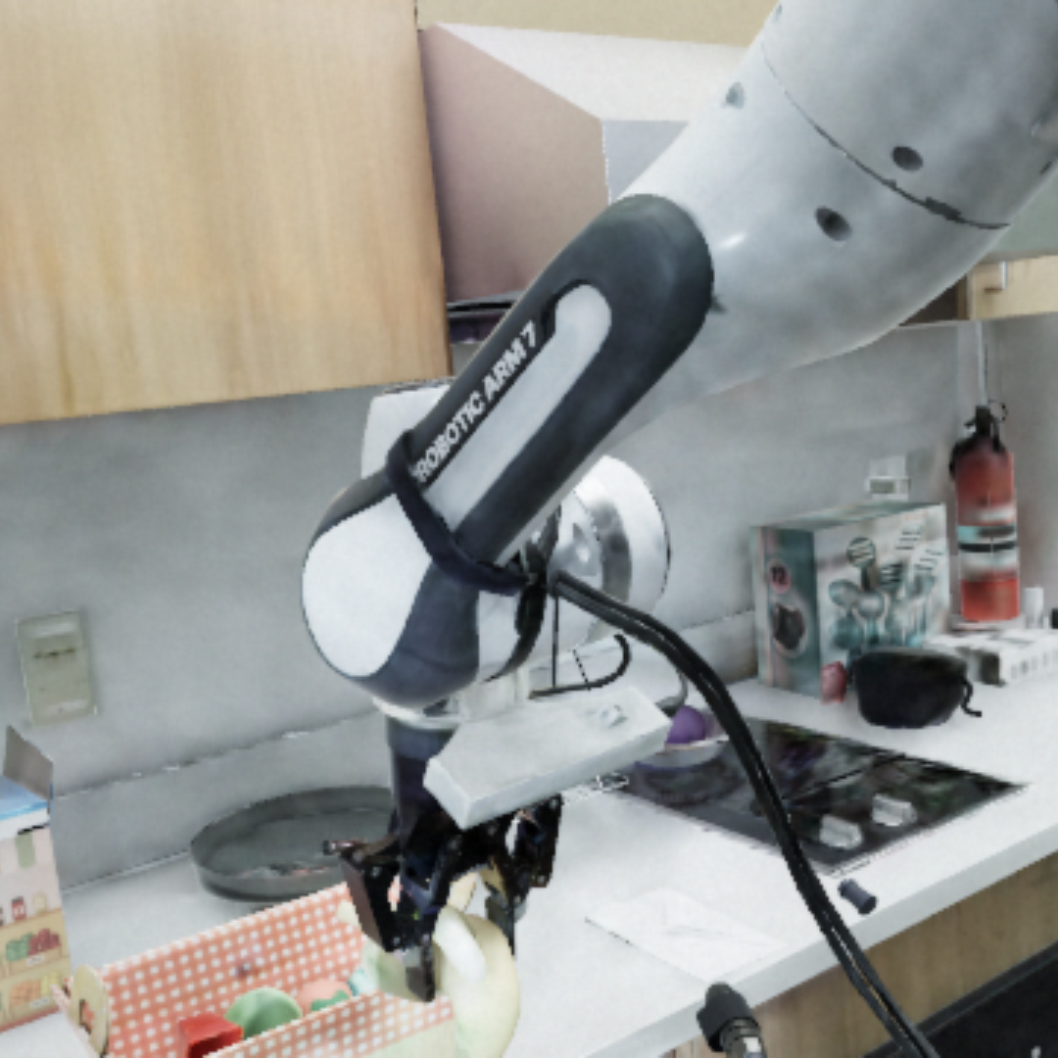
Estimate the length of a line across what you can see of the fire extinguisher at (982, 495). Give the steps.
Real span ≈ 35.9 cm
Opposite edges: (978, 406), (990, 622)
Span in the image = √((990 - 978)² + (622 - 406)²) = 216 px
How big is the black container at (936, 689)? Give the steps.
Real span ≈ 14.9 cm
Opposite edges: (852, 687), (972, 687)
Span in the image = 972 - 852 = 120 px
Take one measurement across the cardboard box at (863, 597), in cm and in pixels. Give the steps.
Real span ≈ 28.4 cm
Opposite edges: (755, 605), (949, 592)
Span in the image = √((949 - 755)² + (605 - 592)²) = 194 px
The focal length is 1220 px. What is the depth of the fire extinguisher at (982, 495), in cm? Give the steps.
Distance from the camera = focal length × real span / span in the image = 1220 × 35.9 / 216 = 202.8 cm
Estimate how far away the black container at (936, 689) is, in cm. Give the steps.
Distance from the camera = focal length × real span / span in the image = 1220 × 14.9 / 120 = 151.5 cm
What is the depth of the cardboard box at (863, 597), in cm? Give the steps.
Distance from the camera = focal length × real span / span in the image = 1220 × 28.4 / 194 = 178.6 cm
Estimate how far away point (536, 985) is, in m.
0.994
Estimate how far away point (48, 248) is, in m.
0.911
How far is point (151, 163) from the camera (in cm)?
95.0
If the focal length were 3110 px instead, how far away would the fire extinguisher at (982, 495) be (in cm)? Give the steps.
Distance from the camera = focal length × real span / span in the image = 3110 × 35.9 / 216 = 516.9 cm
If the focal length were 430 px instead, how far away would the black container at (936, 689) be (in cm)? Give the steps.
Distance from the camera = focal length × real span / span in the image = 430 × 14.9 / 120 = 53.4 cm
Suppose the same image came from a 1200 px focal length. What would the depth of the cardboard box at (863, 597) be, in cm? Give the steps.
Distance from the camera = focal length × real span / span in the image = 1200 × 28.4 / 194 = 175.7 cm
